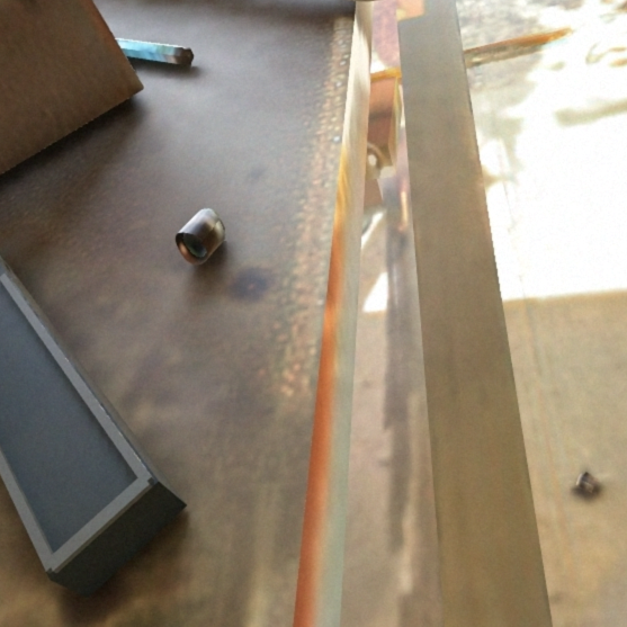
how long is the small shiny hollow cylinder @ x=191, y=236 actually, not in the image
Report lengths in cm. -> 1.5 cm
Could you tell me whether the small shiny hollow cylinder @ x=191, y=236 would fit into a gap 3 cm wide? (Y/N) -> Y
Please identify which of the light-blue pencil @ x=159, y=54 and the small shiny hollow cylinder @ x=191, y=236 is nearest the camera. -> the small shiny hollow cylinder
